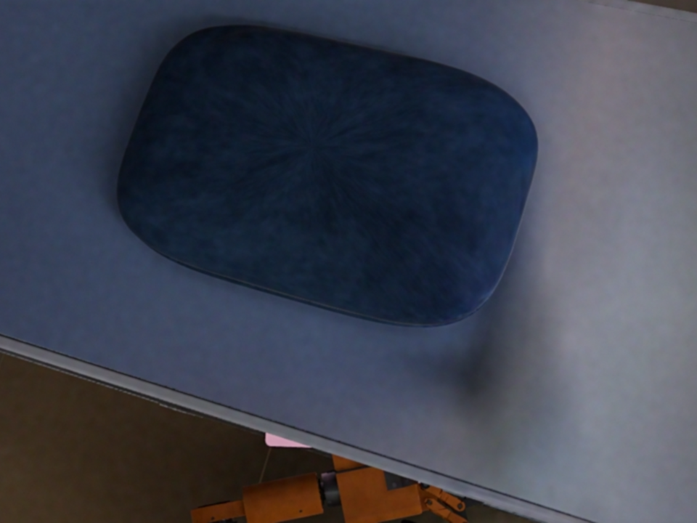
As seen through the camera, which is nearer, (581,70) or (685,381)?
(685,381)

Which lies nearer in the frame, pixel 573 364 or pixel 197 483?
pixel 573 364

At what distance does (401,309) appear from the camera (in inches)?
23.71

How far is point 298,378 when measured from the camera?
63.9 cm

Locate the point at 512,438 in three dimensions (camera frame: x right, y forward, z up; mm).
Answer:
(113, 612, -122)

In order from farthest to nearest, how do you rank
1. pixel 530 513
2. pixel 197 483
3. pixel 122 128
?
pixel 197 483, pixel 122 128, pixel 530 513

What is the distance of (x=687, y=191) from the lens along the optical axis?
64.4cm

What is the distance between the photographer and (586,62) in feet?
2.23

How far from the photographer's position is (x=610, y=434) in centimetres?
60.5

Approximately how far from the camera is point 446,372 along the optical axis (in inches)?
24.75

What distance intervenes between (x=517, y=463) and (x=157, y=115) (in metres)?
0.36

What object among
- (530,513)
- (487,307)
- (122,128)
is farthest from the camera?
(122,128)

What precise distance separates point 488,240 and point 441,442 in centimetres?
14.4

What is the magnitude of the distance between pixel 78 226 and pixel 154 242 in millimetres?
89

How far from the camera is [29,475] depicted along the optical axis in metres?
1.74

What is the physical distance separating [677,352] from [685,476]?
83 mm

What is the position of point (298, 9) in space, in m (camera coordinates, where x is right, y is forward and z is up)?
(-0.041, 0.721, 0.206)

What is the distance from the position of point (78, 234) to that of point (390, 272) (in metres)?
0.26

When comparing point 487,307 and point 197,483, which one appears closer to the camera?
point 487,307

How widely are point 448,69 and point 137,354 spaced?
311 millimetres

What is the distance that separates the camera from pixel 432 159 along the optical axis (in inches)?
23.88

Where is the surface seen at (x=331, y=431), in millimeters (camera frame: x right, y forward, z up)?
(-12, 627, -120)

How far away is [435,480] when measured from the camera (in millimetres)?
611
